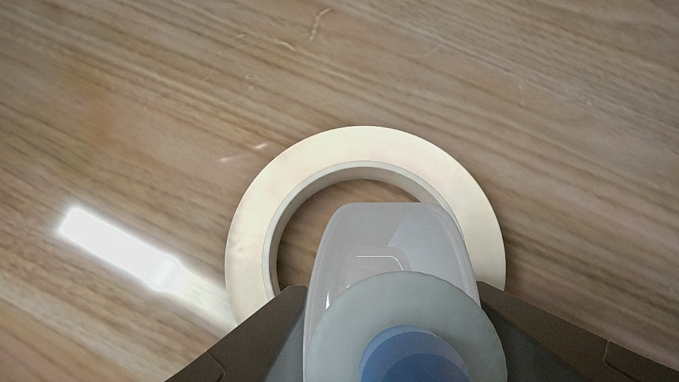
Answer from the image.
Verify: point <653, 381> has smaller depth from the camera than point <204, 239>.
yes
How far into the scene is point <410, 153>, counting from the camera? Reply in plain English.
In camera coordinates, point <410, 153> has a depth of 8.7 inches.
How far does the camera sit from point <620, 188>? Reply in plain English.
The estimated depth of point <620, 188> from the camera is 9.6 inches.
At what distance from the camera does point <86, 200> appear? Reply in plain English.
Point <86, 200> has a depth from the camera of 9.6 inches.
